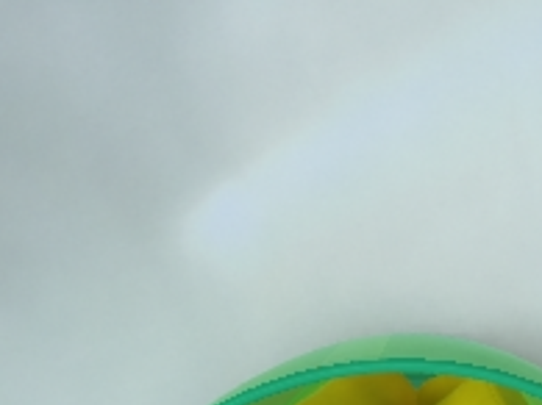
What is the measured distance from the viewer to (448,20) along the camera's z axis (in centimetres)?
22.5

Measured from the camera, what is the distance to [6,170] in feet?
0.768

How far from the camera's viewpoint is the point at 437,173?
22.7 centimetres

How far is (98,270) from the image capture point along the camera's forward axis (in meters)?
0.234

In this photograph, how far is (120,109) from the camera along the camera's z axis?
0.231 meters

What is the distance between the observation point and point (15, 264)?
0.773 feet

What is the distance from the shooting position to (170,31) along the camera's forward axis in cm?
22.9

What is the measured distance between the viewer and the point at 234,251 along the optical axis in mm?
232
